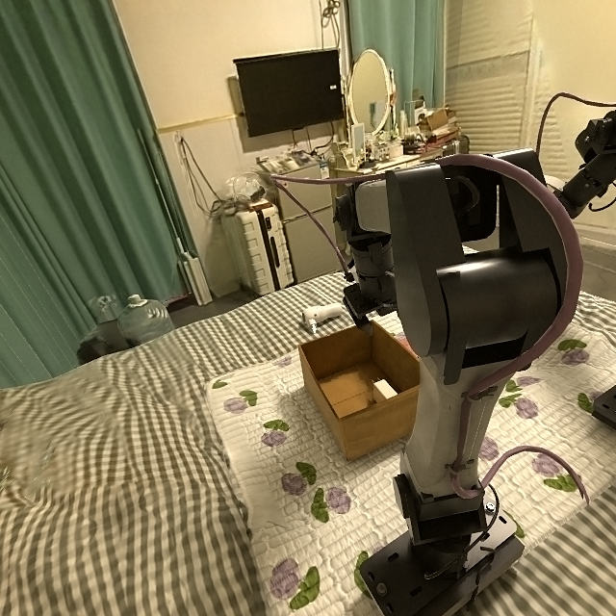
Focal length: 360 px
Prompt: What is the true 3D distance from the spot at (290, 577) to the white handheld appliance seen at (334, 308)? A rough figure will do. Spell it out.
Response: Sixty centimetres

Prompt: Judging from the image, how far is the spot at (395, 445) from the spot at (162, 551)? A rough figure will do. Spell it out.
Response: Forty centimetres

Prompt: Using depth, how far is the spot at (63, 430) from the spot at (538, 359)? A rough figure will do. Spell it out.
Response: One hundred centimetres

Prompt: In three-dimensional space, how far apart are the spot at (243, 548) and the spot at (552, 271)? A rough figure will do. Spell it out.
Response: Fifty-one centimetres

